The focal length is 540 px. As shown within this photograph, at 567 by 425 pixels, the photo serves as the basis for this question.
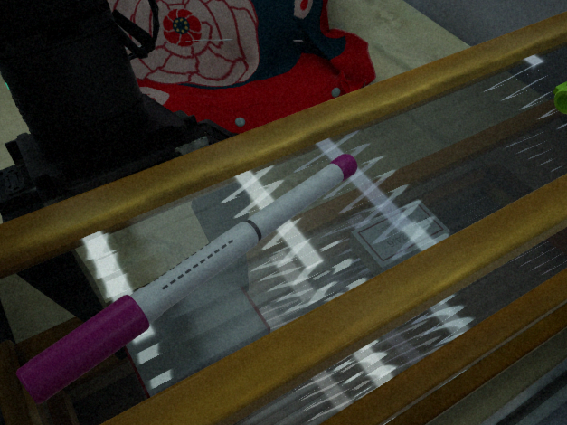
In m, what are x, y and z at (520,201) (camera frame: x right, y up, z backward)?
(0.090, 0.004, -0.206)

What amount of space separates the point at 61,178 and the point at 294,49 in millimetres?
540

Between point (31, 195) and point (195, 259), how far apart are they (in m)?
0.138

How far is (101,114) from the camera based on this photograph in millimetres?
247

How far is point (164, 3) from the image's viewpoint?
69.3cm

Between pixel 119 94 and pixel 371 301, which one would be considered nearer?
pixel 371 301

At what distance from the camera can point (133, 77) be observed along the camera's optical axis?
26.3 cm

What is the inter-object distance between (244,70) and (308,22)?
0.108m

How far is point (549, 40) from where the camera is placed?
0.280m

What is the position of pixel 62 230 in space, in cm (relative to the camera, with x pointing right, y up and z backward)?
(-7.7, -0.6, -19.0)

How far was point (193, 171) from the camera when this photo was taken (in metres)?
0.210

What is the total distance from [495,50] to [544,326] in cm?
29.8

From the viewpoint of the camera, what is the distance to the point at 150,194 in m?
0.202

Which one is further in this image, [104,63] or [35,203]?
[35,203]

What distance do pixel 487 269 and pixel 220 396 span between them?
10.3cm

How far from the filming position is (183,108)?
0.643 metres

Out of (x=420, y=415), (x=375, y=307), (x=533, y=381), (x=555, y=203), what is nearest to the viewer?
(x=375, y=307)

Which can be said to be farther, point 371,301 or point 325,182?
point 325,182

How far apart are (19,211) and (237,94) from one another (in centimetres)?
43.9

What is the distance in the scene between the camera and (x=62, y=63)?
0.232 metres

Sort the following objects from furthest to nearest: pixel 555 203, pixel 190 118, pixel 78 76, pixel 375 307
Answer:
pixel 190 118, pixel 78 76, pixel 555 203, pixel 375 307

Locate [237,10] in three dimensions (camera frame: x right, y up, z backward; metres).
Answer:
(-0.059, 0.259, -0.693)

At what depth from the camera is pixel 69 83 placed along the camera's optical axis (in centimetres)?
23.6
